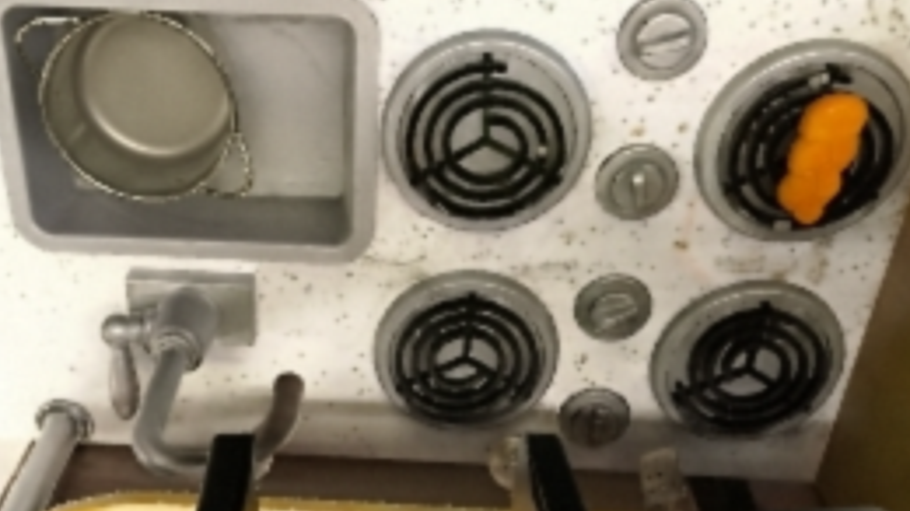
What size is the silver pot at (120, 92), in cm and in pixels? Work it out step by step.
Real span ≈ 13.3 cm
Edges: (42, 111), (237, 101)
Span in pixels = √((237 - 42)² + (111 - 101)²) = 195 px
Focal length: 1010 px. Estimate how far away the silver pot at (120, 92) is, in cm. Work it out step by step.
Distance = focal length · real span / span in pixels = 1010 · 13.3 / 195 = 68.9 cm
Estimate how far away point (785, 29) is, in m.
0.611
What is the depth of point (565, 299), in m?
0.715
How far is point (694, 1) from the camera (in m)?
0.604
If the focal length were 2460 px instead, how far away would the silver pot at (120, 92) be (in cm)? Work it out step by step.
Distance = focal length · real span / span in pixels = 2460 · 13.3 / 195 = 167.8 cm
